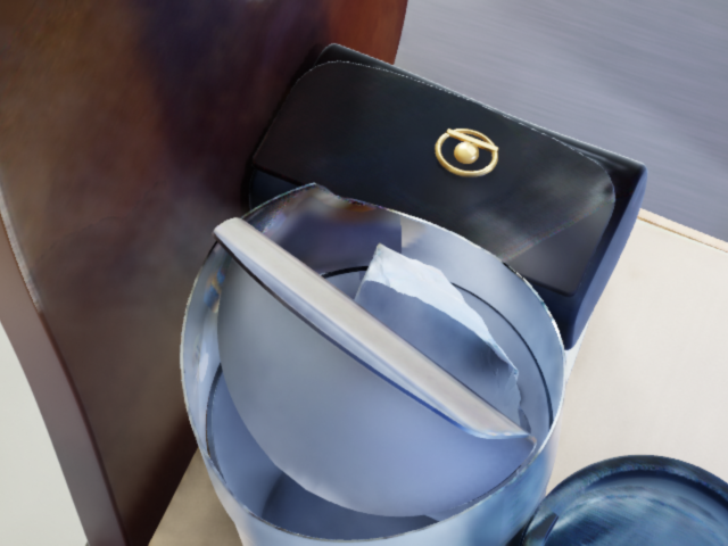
Which is at less depth: the point at 16,454 or the point at 313,208?
Answer:
the point at 313,208
Please determine whether the point at 69,381 is closer to the camera than the point at 5,482. (yes/no)
Answer:
yes
checking depth order, the point at 584,9 or the point at 342,52 nearer the camera?
Answer:
the point at 342,52
